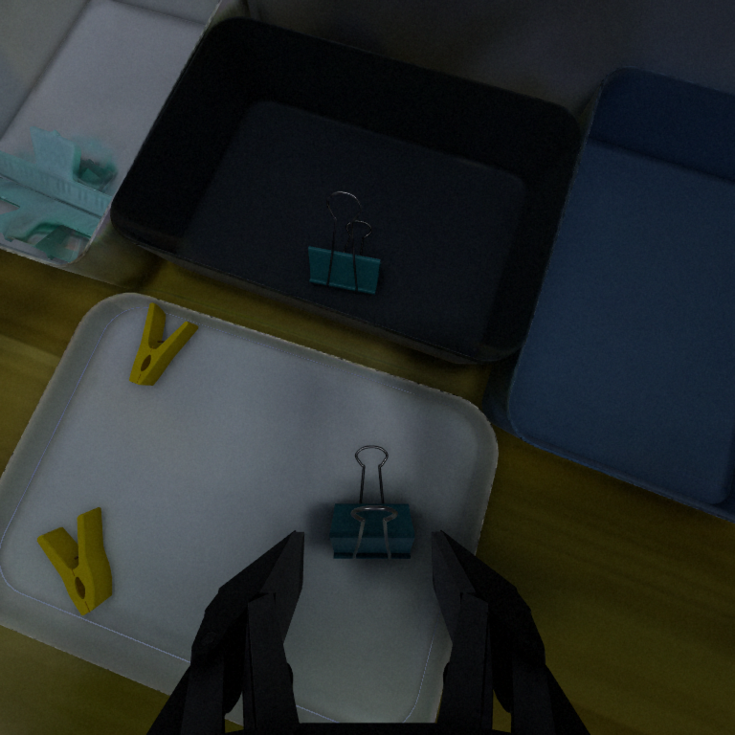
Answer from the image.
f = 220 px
<question>Tell me whether the yellow plastic clip at pixel <154, 352> is closer to the camera than the teal binder clip at pixel <348, 526>.</question>
<answer>No.</answer>
<question>Find the depth of the mint green clip at pixel <44, 233>.</question>
<answer>15.7 cm.</answer>
<question>The dark gray box at pixel <229, 183> is how far from the camera?</question>
<answer>18.2 cm.</answer>
<question>I'd like the distance from the camera to point <16, 89>.</question>
<answer>18.9 cm.</answer>
<question>Judge whether point <397, 133> lies more than 40 cm away from the camera.</question>
<answer>No.</answer>
<question>how far is it point <207, 655> to point <339, 171></question>
<answer>27.6 cm.</answer>
<question>Say the depth of point <207, 655>.</question>
<answer>6.2 cm.</answer>
